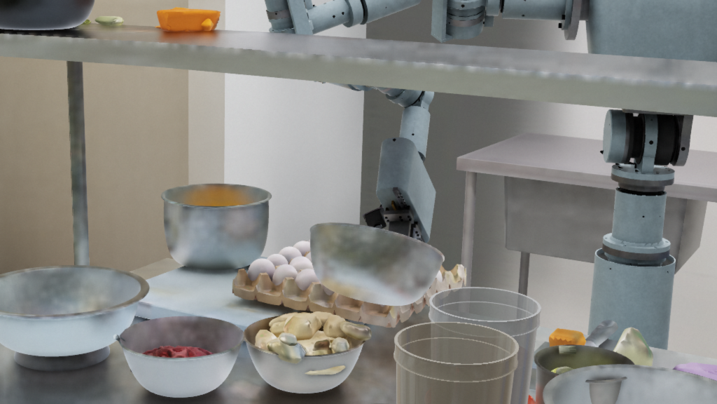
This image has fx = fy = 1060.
From the camera, the orange slab located at <193, 20> is more distant than the empty small steel bowl located at <349, 255> by 0.3 m.
In camera coordinates, the spot at <254, 62> has a depth of 1.3 m.
In camera coordinates, the grey utensil located at <593, 338> has a depth of 1.7 m.
Depth comparison of the spot at <351, 342> and the spot at <197, 296>: the farther is the spot at <197, 296>.
Measured from the camera, the spot at <379, 392> is 1.5 m away.
Of the pair the spot at <424, 75> and the spot at <243, 250>, the one farther out is the spot at <243, 250>.
The distance of the spot at <379, 392> from the grey utensil located at <593, 338> is about 0.4 m.
